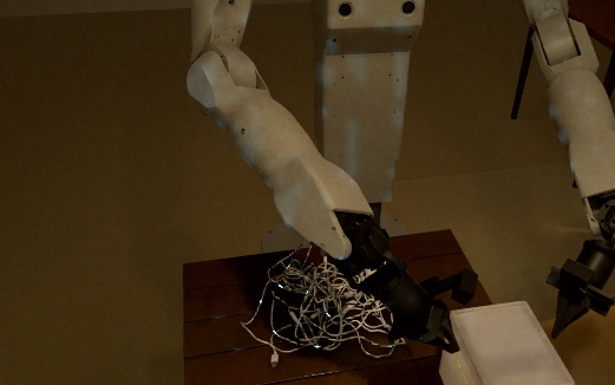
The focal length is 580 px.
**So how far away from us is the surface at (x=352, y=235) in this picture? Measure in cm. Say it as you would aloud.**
seventy-six centimetres

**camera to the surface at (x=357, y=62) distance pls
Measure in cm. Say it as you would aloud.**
one hundred twenty centimetres

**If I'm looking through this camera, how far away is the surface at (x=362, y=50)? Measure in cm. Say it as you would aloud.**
one hundred eighteen centimetres

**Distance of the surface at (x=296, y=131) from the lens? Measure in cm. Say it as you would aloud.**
ninety centimetres

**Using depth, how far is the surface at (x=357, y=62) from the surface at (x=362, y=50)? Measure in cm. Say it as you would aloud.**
three centimetres

